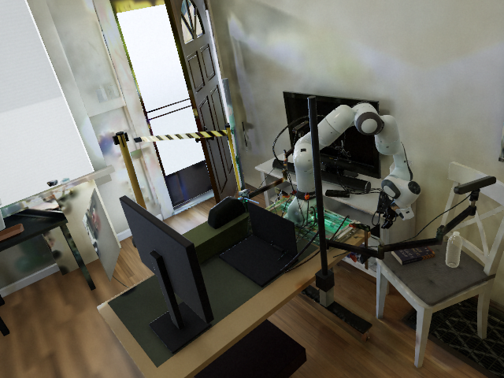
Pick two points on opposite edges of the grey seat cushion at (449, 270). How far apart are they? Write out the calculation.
Real size ~ 42.0 cm
Endpoints: (400, 280), (482, 265)
Size in pixels = sqrt((482 - 400)**2 + (280 - 265)**2) = 83 px
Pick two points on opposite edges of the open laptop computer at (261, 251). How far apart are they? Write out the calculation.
Real size ~ 30.9 cm
Endpoints: (248, 277), (280, 216)
Size in pixels = sqrt((280 - 248)**2 + (277 - 216)**2) = 69 px
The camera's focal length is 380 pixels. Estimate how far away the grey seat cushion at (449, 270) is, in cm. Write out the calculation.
Distance = focal length * real size / size in pixels = 380 * 42.0 / 83 = 192.3 cm
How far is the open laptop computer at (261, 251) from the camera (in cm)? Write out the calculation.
Distance = focal length * real size / size in pixels = 380 * 30.9 / 69 = 170.2 cm
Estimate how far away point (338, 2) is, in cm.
233.9
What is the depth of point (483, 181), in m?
1.493
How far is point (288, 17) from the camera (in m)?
2.730
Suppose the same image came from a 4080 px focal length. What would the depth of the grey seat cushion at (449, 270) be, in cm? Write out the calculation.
Distance = focal length * real size / size in pixels = 4080 * 42.0 / 83 = 2064.6 cm
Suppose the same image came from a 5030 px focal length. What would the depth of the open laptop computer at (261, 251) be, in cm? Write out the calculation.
Distance = focal length * real size / size in pixels = 5030 * 30.9 / 69 = 2252.6 cm
